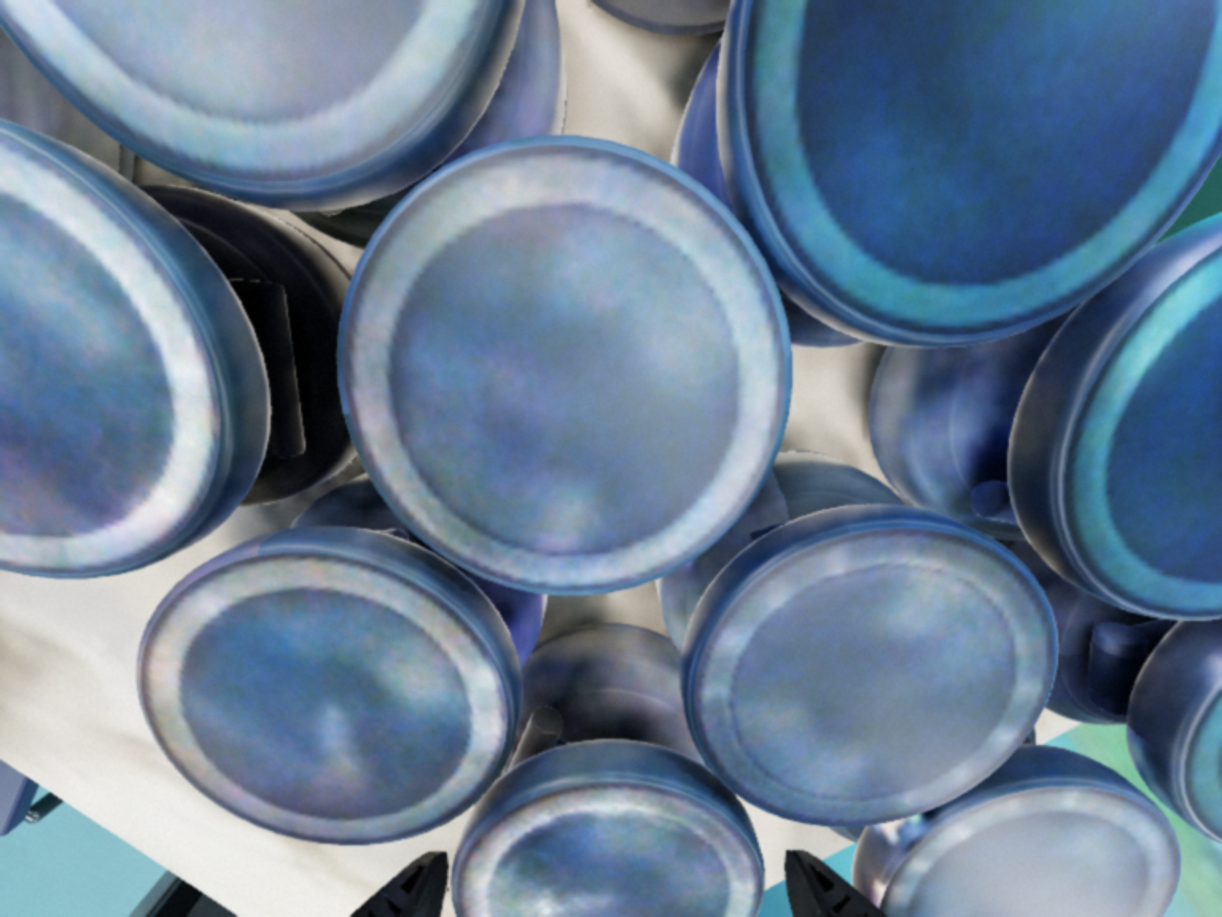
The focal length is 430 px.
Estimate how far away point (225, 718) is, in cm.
7.0
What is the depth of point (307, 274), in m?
0.079
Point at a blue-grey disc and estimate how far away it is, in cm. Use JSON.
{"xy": [592, 309], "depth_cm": 5.4}
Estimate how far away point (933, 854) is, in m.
0.080
